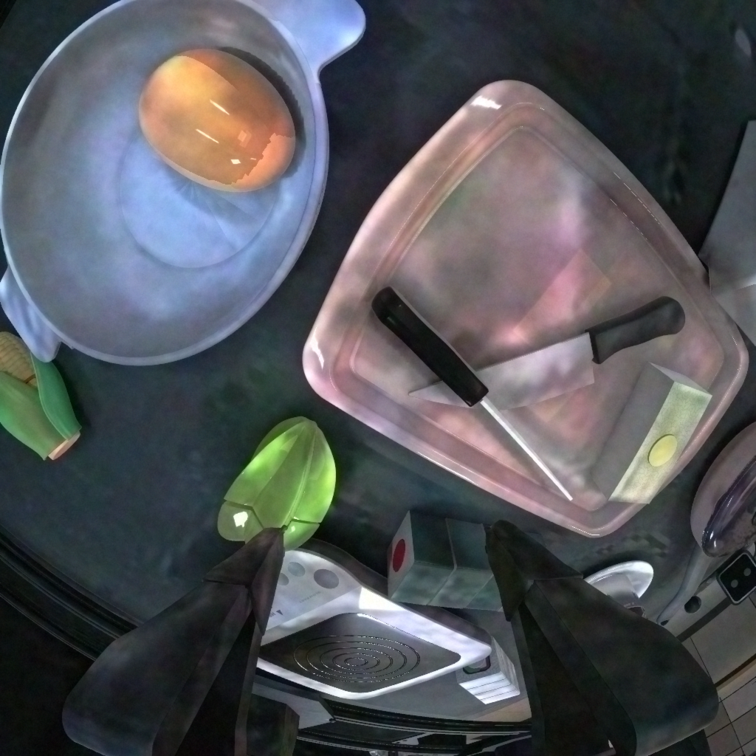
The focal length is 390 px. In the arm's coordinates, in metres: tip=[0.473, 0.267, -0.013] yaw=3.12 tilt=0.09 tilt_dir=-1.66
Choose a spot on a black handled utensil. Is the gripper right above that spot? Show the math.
Black handled utensil: pixel (399, 321)
Where the gripper would land: (382, 429)
Offset right in the image ≈ 0.006 m
Offset up in the image ≈ 0.049 m
Image right, in the arm's axes = (cos(yaw), sin(yaw)) = (cos(3.12), sin(3.12)) = (-1.000, 0.022)
Image up, in the arm's axes = (-sin(yaw), cos(yaw)) = (-0.022, -1.000)
Move = offset right * image right + offset up * image up = 0.006 * (-1.000, 0.022) + 0.049 * (-0.022, -1.000) = (-0.007, -0.049) m
Target = tip + move = (0.473, 0.267) + (-0.007, -0.049) = (0.466, 0.218) m
Length of the move = sqrt((-0.007)^2 + (-0.049)^2) = 0.049 m
Lined up (within 0.02 m)? 0.049 >= 0.02, so no
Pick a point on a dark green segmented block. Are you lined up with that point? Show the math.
Dark green segmented block: pixel (463, 550)
Where the gripper would land: (382, 429)
Offset right in the image ≈ 0.041 m
Offset up in the image ≈ -0.068 m
Image right, in the arm's axes = (cos(yaw), sin(yaw)) = (cos(3.12), sin(3.12)) = (-1.000, 0.022)
Image up, in the arm's axes = (-sin(yaw), cos(yaw)) = (-0.022, -1.000)
Move = offset right * image right + offset up * image up = 0.041 * (-1.000, 0.022) + (-0.068) * (-0.022, -1.000) = (-0.040, 0.069) m
Target = tip + move = (0.473, 0.267) + (-0.040, 0.069) = (0.433, 0.336) m
Length of the move = sqrt((-0.040)^2 + 0.069^2) = 0.080 m
Lined up (within 0.02 m)? 0.080 >= 0.02, so no
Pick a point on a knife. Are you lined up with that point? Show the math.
Knife: pixel (569, 356)
Where the gripper would land: (382, 429)
Offset right in the image ≈ 0.079 m
Offset up in the image ≈ 0.033 m
Image right, in the arm's axes = (cos(yaw), sin(yaw)) = (cos(3.12), sin(3.12)) = (-1.000, 0.022)
Image up, in the arm's axes = (-sin(yaw), cos(yaw)) = (-0.022, -1.000)
Move = offset right * image right + offset up * image up = 0.079 * (-1.000, 0.022) + 0.033 * (-0.022, -1.000) = (-0.080, -0.031) m
Target = tip + move = (0.473, 0.267) + (-0.080, -0.031) = (0.393, 0.236) m
Length of the move = sqrt((-0.080)^2 + (-0.031)^2) = 0.086 m
Lined up (within 0.02 m)? 0.086 >= 0.02, so no
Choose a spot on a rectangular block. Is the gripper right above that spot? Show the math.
Rectangular block: pixel (640, 435)
Where the gripper would land: (382, 429)
Offset right in the image ≈ 0.124 m
Offset up in the image ≈ -0.003 m
Image right, in the arm's axes = (cos(yaw), sin(yaw)) = (cos(3.12), sin(3.12)) = (-1.000, 0.022)
Image up, in the arm's axes = (-sin(yaw), cos(yaw)) = (-0.022, -1.000)
Move = offset right * image right + offset up * image up = 0.124 * (-1.000, 0.022) + (-0.003) * (-0.022, -1.000) = (-0.124, 0.006) m
Target = tip + move = (0.473, 0.267) + (-0.124, 0.006) = (0.349, 0.273) m
Length of the move = sqrt((-0.124)^2 + 0.006^2) = 0.124 m
Lined up (within 0.02 m)? 0.124 >= 0.02, so no
